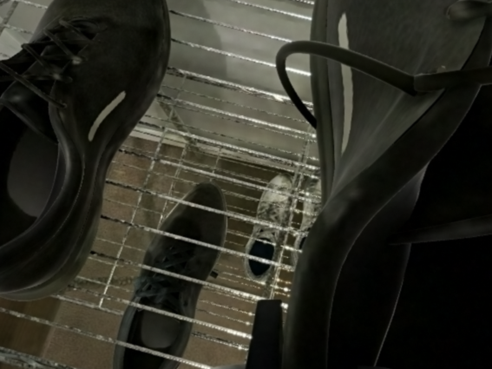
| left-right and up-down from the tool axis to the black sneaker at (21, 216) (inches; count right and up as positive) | (-8.4, -0.8) |
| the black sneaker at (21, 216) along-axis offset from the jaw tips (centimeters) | 18.9 |
